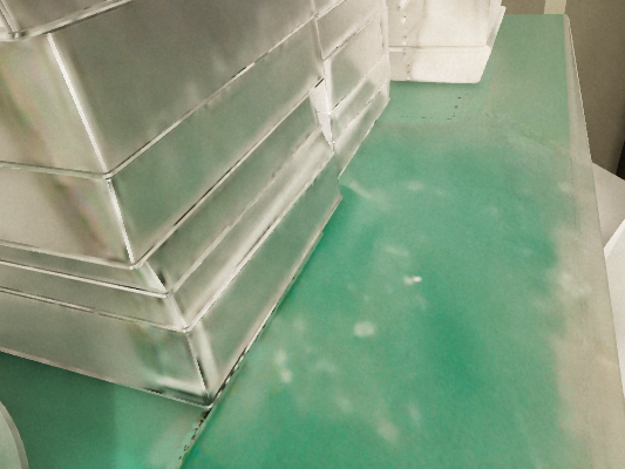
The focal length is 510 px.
<question>How far away does the segmented metal block near column 347, row 144 sit from the point where this was shot, in centimetres?</question>
<answer>49.2 cm</answer>
<question>From where the camera stands, is point column 75, row 196 or point column 255, row 250 closer?</question>
<answer>point column 75, row 196</answer>
<question>Is point column 54, row 116 nearer than 50 cm to the camera or not?</question>
<answer>yes</answer>
